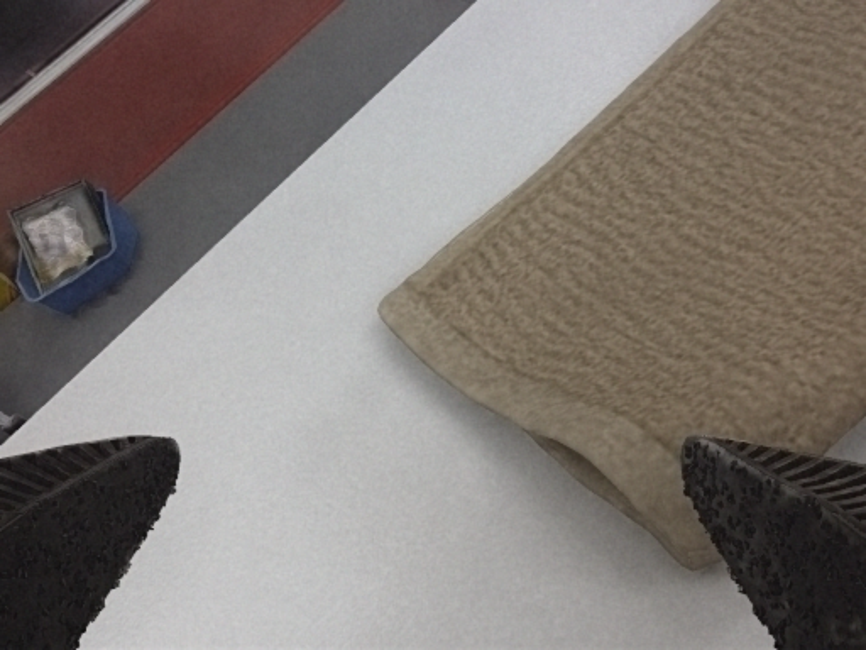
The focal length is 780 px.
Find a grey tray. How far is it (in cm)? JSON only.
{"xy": [100, 237], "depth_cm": 177.2}
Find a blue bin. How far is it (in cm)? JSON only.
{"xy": [122, 253], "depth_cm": 174.7}
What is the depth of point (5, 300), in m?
1.853
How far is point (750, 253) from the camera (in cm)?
26.8
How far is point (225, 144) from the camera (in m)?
1.927
